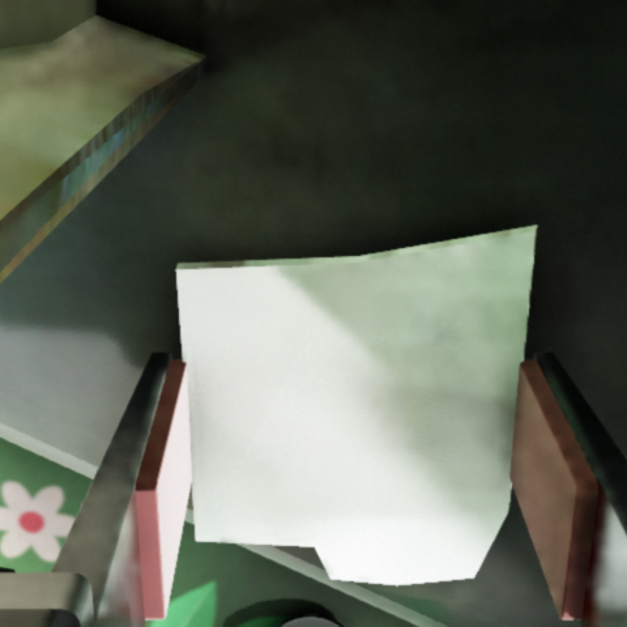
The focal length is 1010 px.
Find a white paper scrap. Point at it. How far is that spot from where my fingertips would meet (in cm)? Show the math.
Where the fingertips would meet: pixel (351, 416), depth ~ 18.1 cm
White paper scrap: pixel (297, 451), depth ~ 18.1 cm
Forward = object depth - fingertip depth = 18.1 - 18.1 = 0.0 cm
Right of the fingertips ~ -1.0 cm
Down from the fingertips ~ 0.6 cm
Total distance = sqrt(forward**2 + right**2 + down**2) = sqrt(0.0**2 + (-1.0)**2 + 0.6**2) = 1.2 cm
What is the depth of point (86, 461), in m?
0.21
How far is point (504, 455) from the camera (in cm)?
18.2
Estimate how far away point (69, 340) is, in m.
0.19
